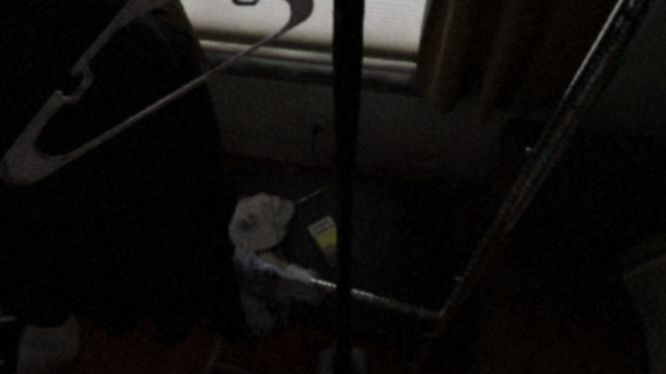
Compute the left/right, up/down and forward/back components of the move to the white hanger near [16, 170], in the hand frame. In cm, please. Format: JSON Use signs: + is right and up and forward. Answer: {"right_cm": -32.0, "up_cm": 10.8, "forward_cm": 19.5}
